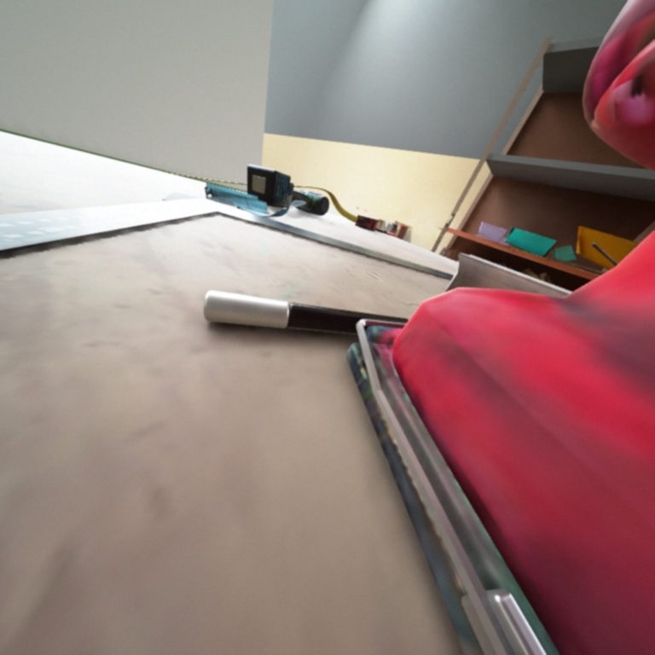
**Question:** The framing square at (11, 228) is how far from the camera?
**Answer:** ~4.3 inches

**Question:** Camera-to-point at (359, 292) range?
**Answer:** ~7.3 inches

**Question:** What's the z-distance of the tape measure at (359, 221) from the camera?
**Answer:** ~28.3 inches

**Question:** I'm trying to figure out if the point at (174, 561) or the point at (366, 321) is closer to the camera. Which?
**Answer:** The point at (174, 561)

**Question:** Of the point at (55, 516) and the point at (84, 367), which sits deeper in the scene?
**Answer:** The point at (84, 367)

